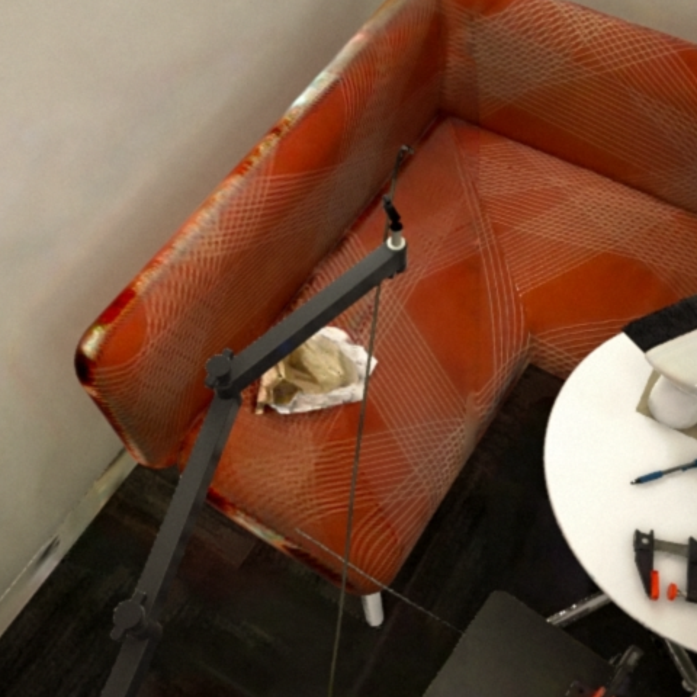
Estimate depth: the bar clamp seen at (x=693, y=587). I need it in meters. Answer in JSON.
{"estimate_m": 1.27}
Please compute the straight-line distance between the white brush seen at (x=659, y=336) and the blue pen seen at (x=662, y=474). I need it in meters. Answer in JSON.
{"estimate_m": 0.23}
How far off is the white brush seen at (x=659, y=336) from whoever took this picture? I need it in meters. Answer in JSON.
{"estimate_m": 1.35}
